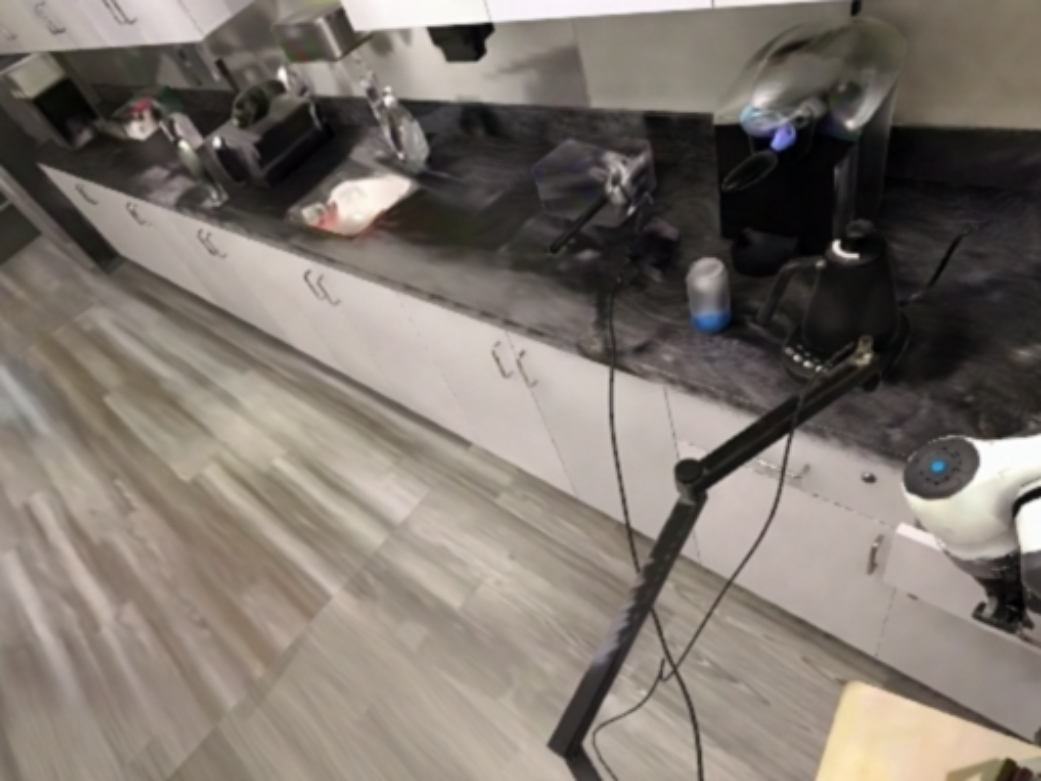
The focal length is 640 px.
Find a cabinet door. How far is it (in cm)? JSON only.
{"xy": [385, 315], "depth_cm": 192.9}
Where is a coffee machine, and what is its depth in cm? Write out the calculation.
Pixel: (817, 152)
Opposite edges: (716, 108), (889, 136)
Span in the image = √((889 − 716)² + (136 − 108)²) = 175 px
Physical span ≈ 28.1 cm
Distance = focal length × physical span ÷ span in the image = 640 × 28.1 ÷ 175 = 102.8 cm
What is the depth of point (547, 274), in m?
1.448
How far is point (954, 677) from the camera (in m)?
1.296
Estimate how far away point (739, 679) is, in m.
1.626
